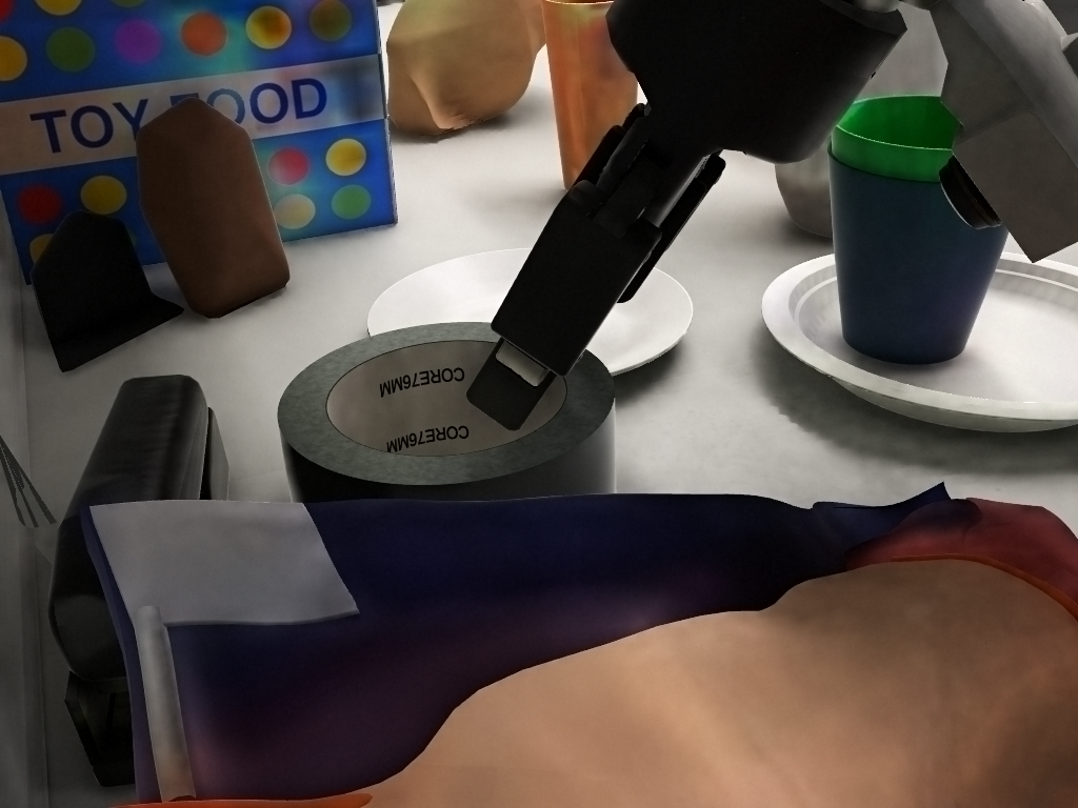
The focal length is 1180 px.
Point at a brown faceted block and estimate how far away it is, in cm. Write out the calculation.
Position in the image: (205, 199)
Edges: (165, 110), (255, 300)
Size in pixels = √((255 - 165)² + (300 - 110)²) = 210 px
True size ≈ 9.7 cm
Depth = focal length · true size / size in pixels = 1180 · 9.7 / 210 = 54.5 cm
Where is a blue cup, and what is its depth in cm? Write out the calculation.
Position in the image: (893, 224)
Edges: (833, 243), (984, 299)
Size in pixels = √((984 - 833)² + (299 - 243)²) = 161 px
True size ≈ 6.4 cm
Depth = focal length · true size / size in pixels = 1180 · 6.4 / 161 = 46.9 cm
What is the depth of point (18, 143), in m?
0.57
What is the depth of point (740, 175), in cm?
71.8
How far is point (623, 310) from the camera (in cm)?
53.9
